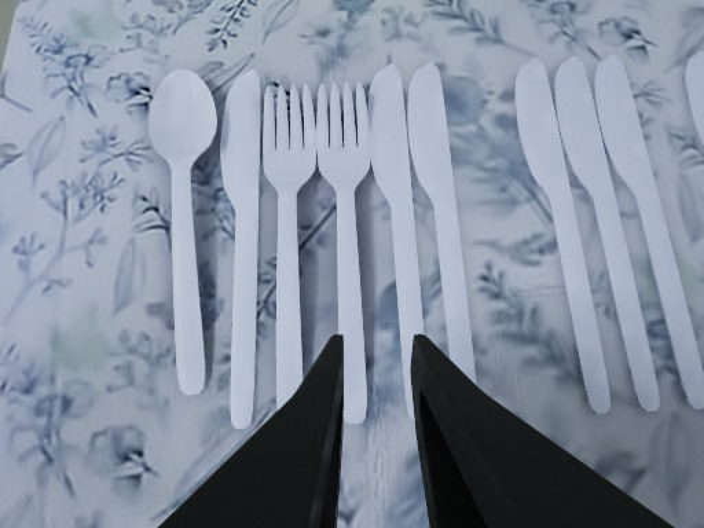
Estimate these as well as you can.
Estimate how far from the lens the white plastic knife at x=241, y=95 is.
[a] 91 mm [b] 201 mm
b
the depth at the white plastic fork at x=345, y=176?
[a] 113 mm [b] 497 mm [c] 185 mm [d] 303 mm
c
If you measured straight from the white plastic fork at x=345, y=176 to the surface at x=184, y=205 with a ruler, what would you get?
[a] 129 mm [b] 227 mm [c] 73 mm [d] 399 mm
c
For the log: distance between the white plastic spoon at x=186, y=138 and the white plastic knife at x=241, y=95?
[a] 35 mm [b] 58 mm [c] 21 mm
a
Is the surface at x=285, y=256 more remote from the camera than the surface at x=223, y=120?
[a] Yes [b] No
b
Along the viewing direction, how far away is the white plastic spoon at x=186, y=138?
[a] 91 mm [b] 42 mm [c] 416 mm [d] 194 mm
d
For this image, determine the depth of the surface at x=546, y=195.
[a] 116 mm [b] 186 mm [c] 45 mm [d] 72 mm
b
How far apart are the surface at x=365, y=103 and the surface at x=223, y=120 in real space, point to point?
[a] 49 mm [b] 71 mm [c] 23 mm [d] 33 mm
b
